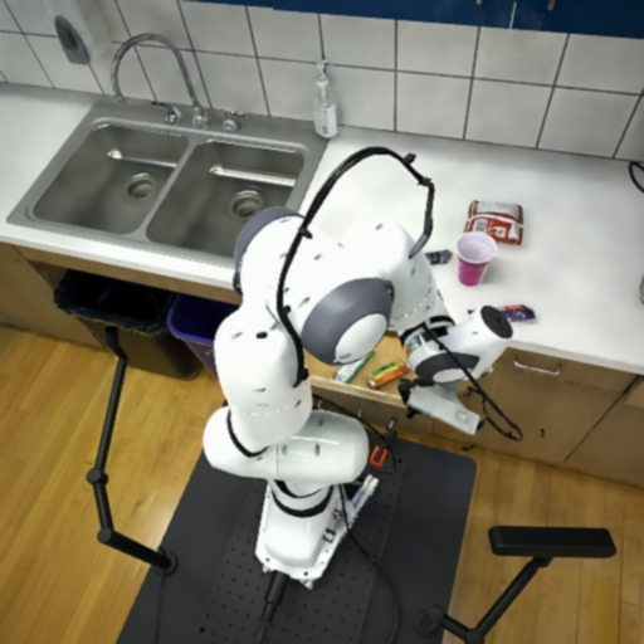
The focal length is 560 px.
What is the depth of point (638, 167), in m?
1.50
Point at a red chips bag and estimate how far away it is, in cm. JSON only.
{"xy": [503, 224], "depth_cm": 138.2}
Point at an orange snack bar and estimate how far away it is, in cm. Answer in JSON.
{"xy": [394, 374], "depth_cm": 139.8}
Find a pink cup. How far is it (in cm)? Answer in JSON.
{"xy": [479, 245], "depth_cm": 131.8}
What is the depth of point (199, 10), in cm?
152.6
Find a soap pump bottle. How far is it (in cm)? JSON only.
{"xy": [321, 105], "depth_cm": 158.8}
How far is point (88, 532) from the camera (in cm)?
199.1
